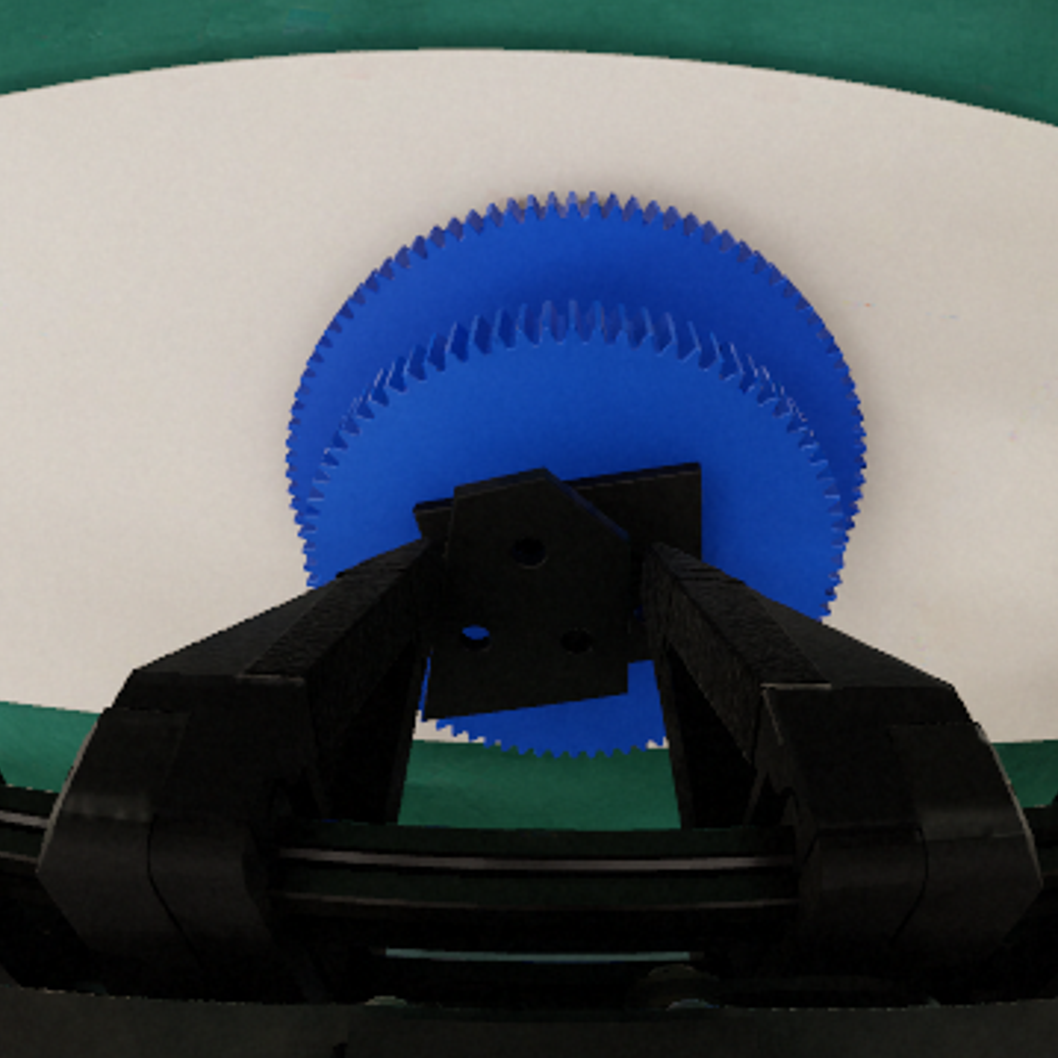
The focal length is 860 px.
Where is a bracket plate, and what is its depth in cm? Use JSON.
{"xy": [467, 679], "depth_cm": 16.7}
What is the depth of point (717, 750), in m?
0.132
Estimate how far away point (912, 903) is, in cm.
7.4
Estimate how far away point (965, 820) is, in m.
0.075
